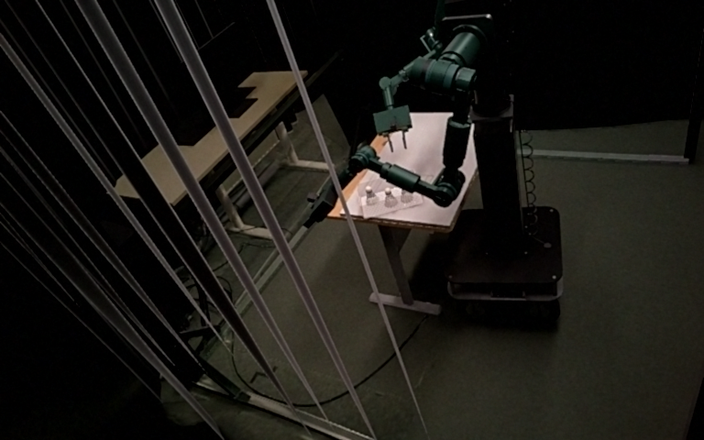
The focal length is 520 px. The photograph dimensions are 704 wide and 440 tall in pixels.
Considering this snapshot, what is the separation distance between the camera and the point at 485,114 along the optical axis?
177.9 centimetres

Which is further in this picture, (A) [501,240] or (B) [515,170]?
(A) [501,240]

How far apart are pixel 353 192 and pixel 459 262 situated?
557mm

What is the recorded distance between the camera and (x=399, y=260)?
2.376 m

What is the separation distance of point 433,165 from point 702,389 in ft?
4.778

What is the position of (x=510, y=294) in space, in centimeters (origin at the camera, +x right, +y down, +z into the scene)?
(65.4, 30.9, 213.3)

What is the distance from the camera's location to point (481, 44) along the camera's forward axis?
141.8cm

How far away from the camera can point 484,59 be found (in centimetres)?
145.2

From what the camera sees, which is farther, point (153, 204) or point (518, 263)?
point (518, 263)

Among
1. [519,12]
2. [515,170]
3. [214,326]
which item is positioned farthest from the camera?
[519,12]

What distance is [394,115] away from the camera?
217.7 cm

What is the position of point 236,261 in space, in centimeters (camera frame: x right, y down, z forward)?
(-19.7, 7.1, 87.5)

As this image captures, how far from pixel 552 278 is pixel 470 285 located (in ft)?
1.145

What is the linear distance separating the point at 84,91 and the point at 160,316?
834mm

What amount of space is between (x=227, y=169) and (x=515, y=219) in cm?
144.3

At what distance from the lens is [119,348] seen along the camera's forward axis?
2.371 m

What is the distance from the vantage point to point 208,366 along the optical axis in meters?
2.411

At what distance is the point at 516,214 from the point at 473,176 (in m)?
0.253

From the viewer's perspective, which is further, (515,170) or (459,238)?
(459,238)

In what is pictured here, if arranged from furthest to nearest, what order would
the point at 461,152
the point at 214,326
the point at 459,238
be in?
the point at 214,326 → the point at 459,238 → the point at 461,152

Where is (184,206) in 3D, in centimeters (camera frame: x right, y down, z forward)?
(-79.9, -6.3, 246.0)

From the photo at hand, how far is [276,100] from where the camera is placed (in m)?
3.297

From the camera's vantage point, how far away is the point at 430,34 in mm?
2215
